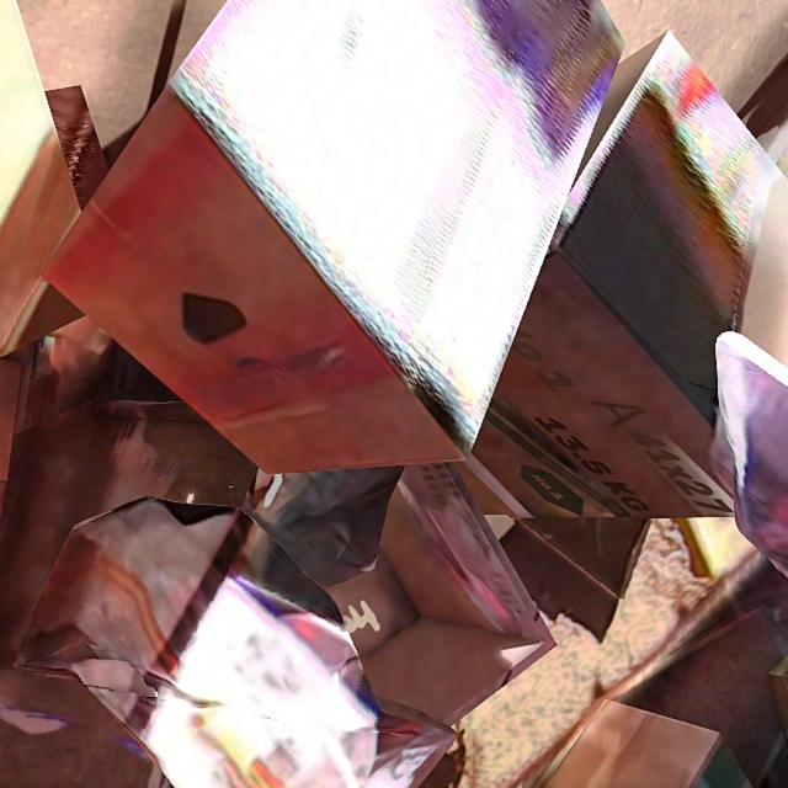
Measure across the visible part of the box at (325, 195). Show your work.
Physical size ~ 28.6 cm
Edges: (139, 125), (536, 276)
Apparent size = sqrt((536 - 139)**2 + (276 - 125)**2) = 425 px
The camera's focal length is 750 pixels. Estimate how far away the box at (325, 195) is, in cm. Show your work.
Distance from the camera = focal length * physical size / apparent size = 750 * 28.6 / 425 = 50.5 cm
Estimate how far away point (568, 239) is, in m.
0.61
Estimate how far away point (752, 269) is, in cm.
72.2
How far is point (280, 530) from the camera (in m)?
0.88
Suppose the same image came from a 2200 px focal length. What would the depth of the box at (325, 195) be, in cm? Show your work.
Distance from the camera = focal length * physical size / apparent size = 2200 * 28.6 / 425 = 148.0 cm
